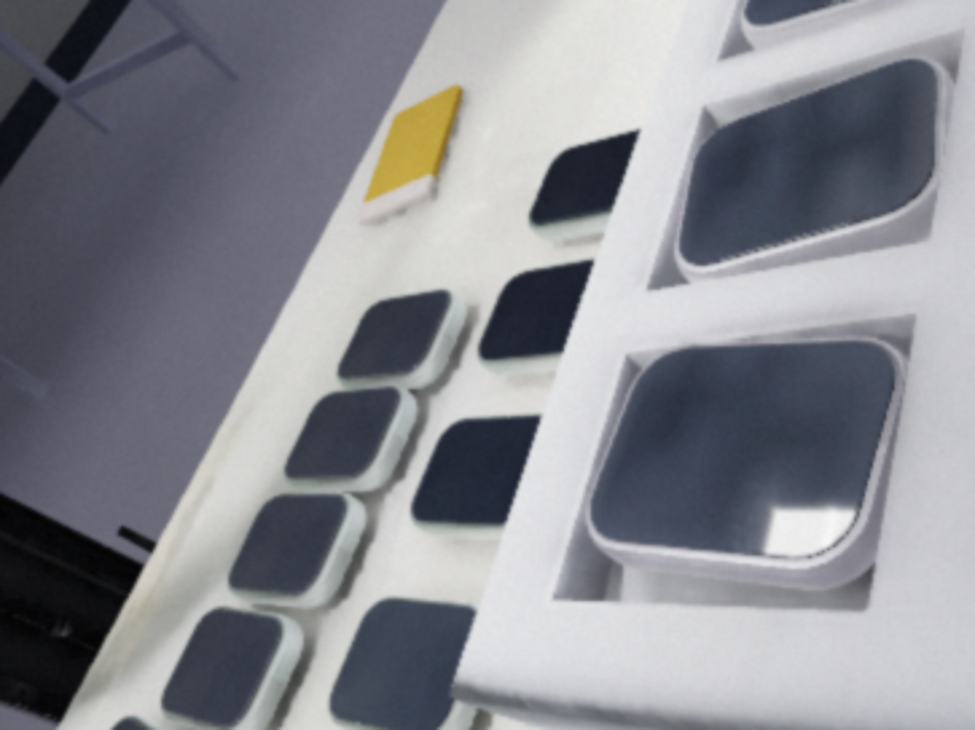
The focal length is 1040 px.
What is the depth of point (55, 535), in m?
0.869
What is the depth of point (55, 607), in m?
0.899
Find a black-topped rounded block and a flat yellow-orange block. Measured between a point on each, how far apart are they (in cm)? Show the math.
Black-topped rounded block: at (296, 530), depth ≈ 32.5 cm
Flat yellow-orange block: at (406, 154), depth ≈ 43.8 cm
Difference in the image plane ≈ 14.9 cm
Depth difference = 43.8 - 32.5 = 11.3 cm
Distance = √(difference in the image plane² + depth difference²) = √(14.9² + 11.3²) = 18.7 cm
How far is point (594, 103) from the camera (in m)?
0.386
